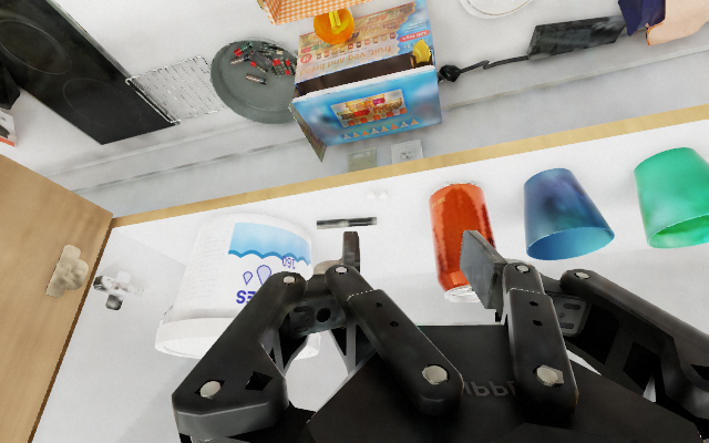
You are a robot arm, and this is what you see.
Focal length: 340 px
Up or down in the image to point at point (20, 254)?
To line up on point (20, 254), the camera view shows the gripper should go down.
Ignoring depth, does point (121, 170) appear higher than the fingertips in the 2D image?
Yes.
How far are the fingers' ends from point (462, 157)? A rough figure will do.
Measured at the fingertips, my distance to point (462, 157) is 0.22 m.
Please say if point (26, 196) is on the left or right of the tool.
From the hand's current position, point (26, 196) is to the left.
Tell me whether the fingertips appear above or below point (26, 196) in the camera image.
The fingertips appear below point (26, 196) in the camera image.
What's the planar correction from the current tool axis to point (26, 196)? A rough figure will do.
In gripper coordinates, pointing the fingers straight at point (26, 196) calls for a shift of 0.39 m left and 0.04 m down.
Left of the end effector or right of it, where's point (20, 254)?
From the hand's current position, point (20, 254) is to the left.
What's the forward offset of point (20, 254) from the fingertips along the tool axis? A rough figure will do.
Measured along the approach axis, the fingertips are short of point (20, 254) by 0.17 m.
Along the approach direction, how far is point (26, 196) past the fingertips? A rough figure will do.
The axial distance from the jaws to point (26, 196) is 0.21 m.
